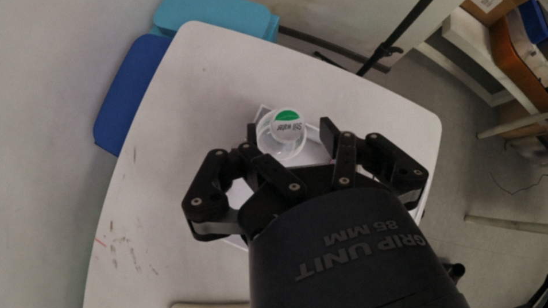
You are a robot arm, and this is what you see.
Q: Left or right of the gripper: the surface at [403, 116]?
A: right
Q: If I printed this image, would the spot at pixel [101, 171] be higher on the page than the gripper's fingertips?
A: no
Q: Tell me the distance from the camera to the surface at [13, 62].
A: 215 mm
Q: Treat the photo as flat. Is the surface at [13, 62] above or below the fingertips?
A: above
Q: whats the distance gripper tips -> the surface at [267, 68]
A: 235 mm
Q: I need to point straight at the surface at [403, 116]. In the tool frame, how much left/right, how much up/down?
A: 269 mm right, then 59 mm down
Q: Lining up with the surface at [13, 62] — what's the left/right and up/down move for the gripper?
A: 398 mm left, then 89 mm up
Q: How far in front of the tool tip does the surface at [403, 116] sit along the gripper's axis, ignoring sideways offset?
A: 170 mm
